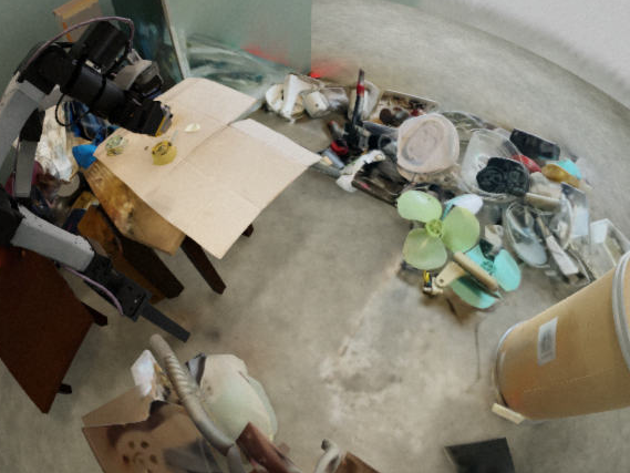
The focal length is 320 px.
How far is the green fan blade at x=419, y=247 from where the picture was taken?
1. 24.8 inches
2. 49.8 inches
2.
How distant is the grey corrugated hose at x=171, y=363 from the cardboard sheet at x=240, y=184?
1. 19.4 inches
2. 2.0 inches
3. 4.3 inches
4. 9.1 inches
1.
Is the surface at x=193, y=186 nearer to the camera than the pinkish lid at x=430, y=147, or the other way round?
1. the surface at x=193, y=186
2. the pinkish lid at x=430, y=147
1.
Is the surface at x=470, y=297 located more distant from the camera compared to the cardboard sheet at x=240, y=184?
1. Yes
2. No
1.
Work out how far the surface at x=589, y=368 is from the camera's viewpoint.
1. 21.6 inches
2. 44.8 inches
1.
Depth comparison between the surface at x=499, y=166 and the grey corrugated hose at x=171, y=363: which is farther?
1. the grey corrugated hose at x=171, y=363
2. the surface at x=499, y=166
2.
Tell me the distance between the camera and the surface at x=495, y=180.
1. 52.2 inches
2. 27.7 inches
1.
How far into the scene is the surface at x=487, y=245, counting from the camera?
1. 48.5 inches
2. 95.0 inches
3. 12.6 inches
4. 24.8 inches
1.
